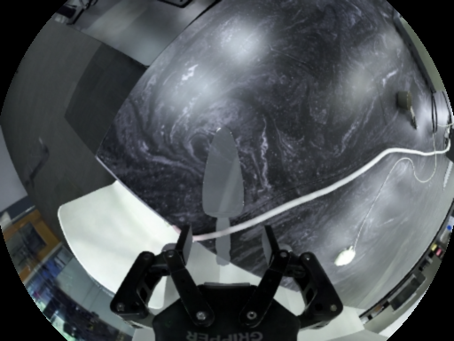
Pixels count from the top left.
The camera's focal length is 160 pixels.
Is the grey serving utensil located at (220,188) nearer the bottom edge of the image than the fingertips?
no
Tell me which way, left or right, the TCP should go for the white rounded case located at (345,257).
right
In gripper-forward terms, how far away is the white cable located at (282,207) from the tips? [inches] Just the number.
1.4
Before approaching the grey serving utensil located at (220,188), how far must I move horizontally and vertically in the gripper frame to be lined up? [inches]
left: 0.3, up: 0.7
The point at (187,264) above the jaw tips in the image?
no
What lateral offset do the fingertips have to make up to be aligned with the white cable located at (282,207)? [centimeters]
right: 7.1
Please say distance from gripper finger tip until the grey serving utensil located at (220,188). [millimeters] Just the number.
65
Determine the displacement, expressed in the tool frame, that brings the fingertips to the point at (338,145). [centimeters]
right: 17.1, up: 7.9, forward: 7.3
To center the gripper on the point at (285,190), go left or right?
right
